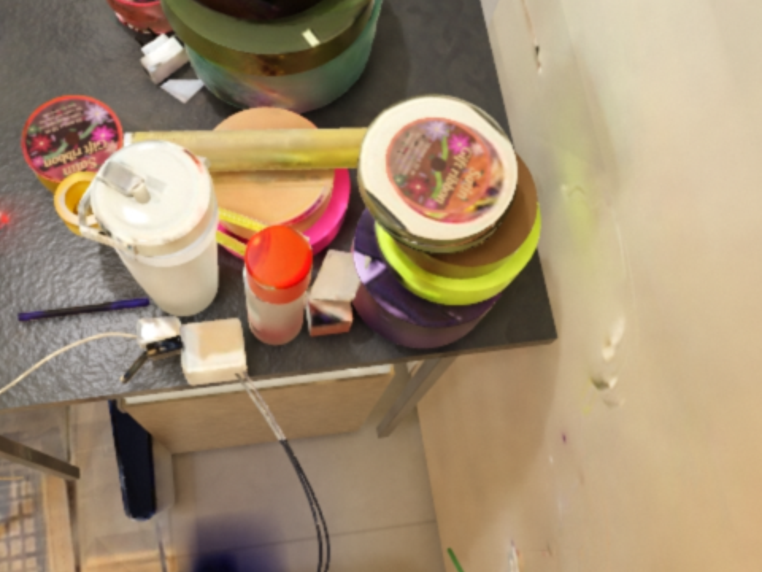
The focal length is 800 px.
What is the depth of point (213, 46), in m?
0.767
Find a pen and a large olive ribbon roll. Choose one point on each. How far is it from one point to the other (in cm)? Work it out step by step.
Pen: pixel (142, 304), depth ~ 81.6 cm
Large olive ribbon roll: pixel (286, 37), depth ~ 76.7 cm
Offset in the image plane ~ 29.9 cm
Depth offset = 81.6 - 76.7 = 4.9 cm
Straight-line distance = sqrt(offset in the image plane**2 + depth offset**2) = sqrt(29.9**2 + 4.9**2) = 30.3 cm
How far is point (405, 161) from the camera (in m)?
0.653
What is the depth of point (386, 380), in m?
1.203
